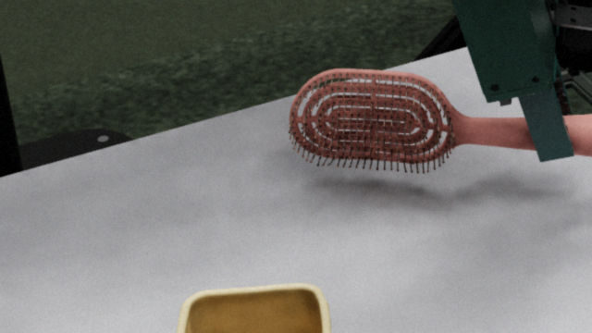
- Tell me the distance from the camera to the spot at pixel [282, 184]. Use cm. A rough figure will do. Return JSON.
- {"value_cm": 103}
- Please report the distance between the lens and the pink hairbrush at [500, 136]. Use cm. A rough figure will do. Return JSON.
- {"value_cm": 97}
- What is the depth value of the spot at pixel [447, 140]? Use cm. A rough figure will do. Return JSON.
- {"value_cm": 98}
